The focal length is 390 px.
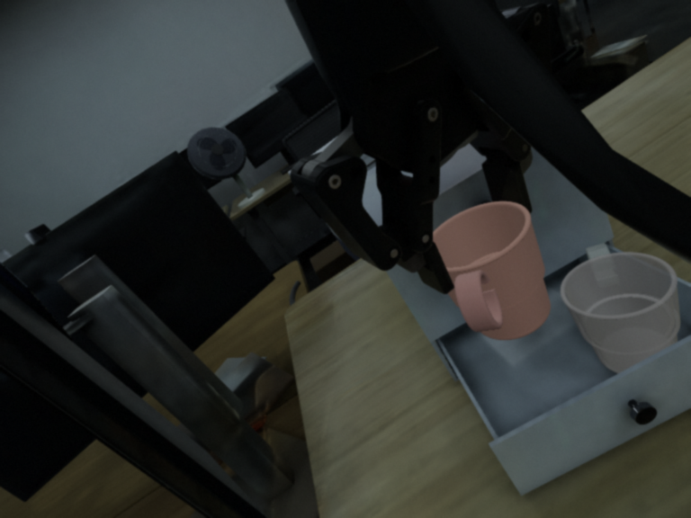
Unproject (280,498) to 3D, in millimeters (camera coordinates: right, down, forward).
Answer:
(-92, 339, 551)

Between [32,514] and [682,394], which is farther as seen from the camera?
[32,514]

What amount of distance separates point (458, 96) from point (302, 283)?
991mm

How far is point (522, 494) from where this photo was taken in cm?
24.6

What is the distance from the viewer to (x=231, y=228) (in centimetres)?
86.0

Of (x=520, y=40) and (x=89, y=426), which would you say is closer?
(x=520, y=40)

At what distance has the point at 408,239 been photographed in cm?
18.8

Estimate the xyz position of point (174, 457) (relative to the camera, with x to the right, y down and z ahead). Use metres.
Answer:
(-0.103, 0.119, 0.234)

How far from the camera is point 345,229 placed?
0.164m

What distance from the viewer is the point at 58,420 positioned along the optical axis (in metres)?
0.693

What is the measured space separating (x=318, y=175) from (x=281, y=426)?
2.111 feet

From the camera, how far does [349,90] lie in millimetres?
148

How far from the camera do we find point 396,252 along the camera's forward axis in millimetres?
178

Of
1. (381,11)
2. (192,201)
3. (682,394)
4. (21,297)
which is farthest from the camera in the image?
(192,201)

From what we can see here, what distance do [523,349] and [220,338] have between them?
0.969m

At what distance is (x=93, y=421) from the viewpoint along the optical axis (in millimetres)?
206

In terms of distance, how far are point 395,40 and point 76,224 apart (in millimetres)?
768
